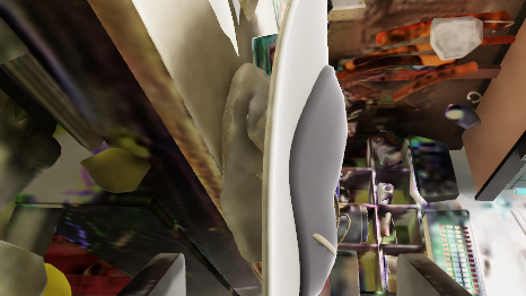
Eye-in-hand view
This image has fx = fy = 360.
lateral/vertical alignment correction for the surface at (317, 62)
(in centimetres) Round it. Spell it out. Right two centimetres, up eight centimetres.
Where's the surface at (35, 129) relative to the claw, left or right? Left.
Fingertips: closer than 7.9 centimetres to the white hat at (291, 199)? No.
I need the distance from the fingertips to the surface at (314, 85). (in centimetres) Round it. Spell it out. Seventeen centimetres.
